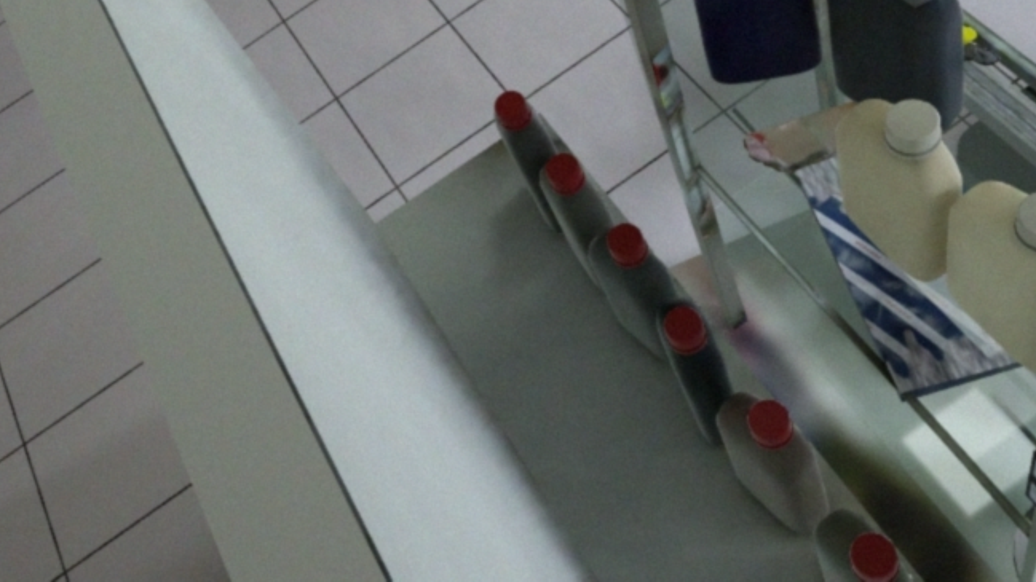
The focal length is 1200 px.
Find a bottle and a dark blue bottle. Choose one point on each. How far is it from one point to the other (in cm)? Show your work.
Bottle: pixel (797, 483), depth ≈ 119.5 cm
Dark blue bottle: pixel (739, 21), depth ≈ 123.4 cm
Offset in the image plane ≈ 46.6 cm
Depth offset = 123.4 - 119.5 = 3.9 cm
Distance = √(offset in the image plane² + depth offset²) = √(46.6² + 3.9²) = 46.8 cm
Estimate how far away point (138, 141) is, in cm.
54.9
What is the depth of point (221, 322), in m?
0.48
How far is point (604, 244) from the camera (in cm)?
135.8
